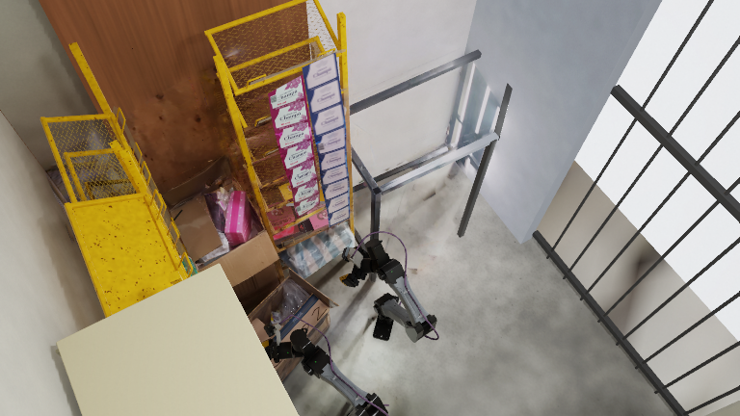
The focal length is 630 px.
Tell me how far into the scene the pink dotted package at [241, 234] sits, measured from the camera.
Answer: 2.10 metres
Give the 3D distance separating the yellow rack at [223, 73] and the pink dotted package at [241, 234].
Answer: 0.71 metres
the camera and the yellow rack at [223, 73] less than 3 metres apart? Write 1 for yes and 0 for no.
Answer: 1
